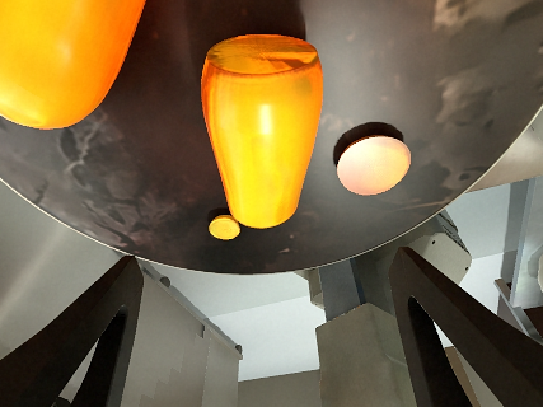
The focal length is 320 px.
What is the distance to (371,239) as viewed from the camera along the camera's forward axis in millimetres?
268

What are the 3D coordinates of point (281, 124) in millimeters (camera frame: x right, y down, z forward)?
(4, -34, 136)

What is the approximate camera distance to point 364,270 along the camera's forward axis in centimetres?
83.9

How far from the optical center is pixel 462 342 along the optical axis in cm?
7.3

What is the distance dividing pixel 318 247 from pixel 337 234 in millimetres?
21

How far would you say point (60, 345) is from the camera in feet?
0.211

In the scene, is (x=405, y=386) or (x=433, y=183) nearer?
(x=433, y=183)

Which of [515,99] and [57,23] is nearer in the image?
[57,23]

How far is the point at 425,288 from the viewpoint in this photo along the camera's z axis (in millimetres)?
87

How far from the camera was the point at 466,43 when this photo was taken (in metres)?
0.167

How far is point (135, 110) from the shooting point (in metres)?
0.185

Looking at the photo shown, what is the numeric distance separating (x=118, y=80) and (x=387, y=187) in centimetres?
17.6

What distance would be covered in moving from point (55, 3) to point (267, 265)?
0.231 m

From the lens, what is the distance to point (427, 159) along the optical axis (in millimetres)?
215

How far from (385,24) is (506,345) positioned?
0.491 feet

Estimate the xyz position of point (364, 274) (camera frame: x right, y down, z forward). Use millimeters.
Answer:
(235, 180, 826)

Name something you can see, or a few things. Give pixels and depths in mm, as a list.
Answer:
- thick orange carrot chunk [274,136]: 139 mm

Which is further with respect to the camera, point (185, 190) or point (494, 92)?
point (185, 190)
